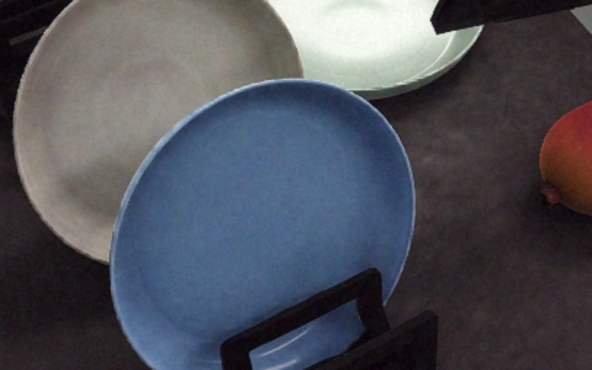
Question: How much distance separates the camera from point (483, 163)? [millimeters] Tell me briefly.
Answer: From the lens, point (483, 163) is about 1033 mm away.

Question: Does point (34, 345) fall at a range of less than 730 mm from the camera?
Answer: No

Question: Point (422, 25) further away than point (197, 236)?
Answer: Yes

Question: How far is point (427, 226) from where the picture was taken? [millimeters] Tell me briefly.
Answer: Point (427, 226) appears at a camera distance of 996 mm.

Question: How far away from the viewer does point (207, 340) sit? [millimeters] Tell me briefly.
Answer: The estimated depth of point (207, 340) from the camera is 888 mm.

Question: Point (375, 127) is how far from the camera? [millimeters] Tell me briefly.
Answer: In camera coordinates, point (375, 127) has a depth of 876 mm.

Question: I want to know how far point (483, 163) is from point (197, 236). [millimeters] Tell me briefly.
Answer: A string stretched from point (483, 163) to point (197, 236) would measure 259 mm.

